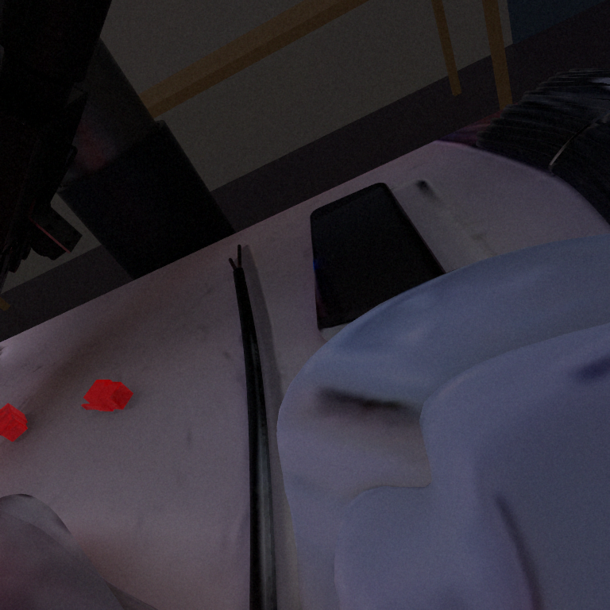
Prompt: Depth to the spot at pixel (302, 564), please. Report lengths in inches. Format: JSON
Response: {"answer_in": 6.6}

Prompt: From where the camera stands, is the single black cable @ (268, 586) or the loose red housing @ (106, 400) closer? Format: JSON
Response: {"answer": "single black cable"}

Prompt: What's the depth of the spot at pixel (504, 334) in this frame in inches? Format: JSON
Response: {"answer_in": 6.2}

Prompt: Let me know the depth of the spot at pixel (110, 191). Report lengths in inches. Format: JSON
Response: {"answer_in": 19.0}

